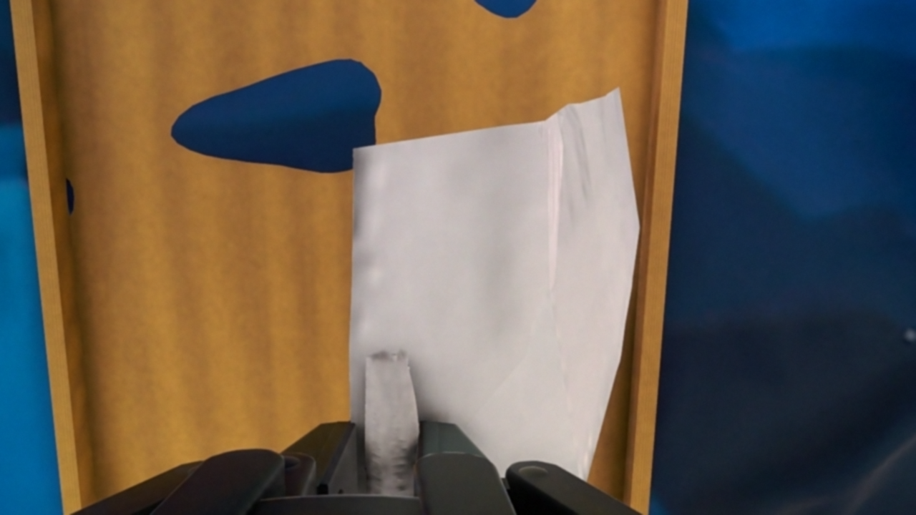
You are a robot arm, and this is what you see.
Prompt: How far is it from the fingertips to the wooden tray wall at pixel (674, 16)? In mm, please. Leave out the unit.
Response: 239

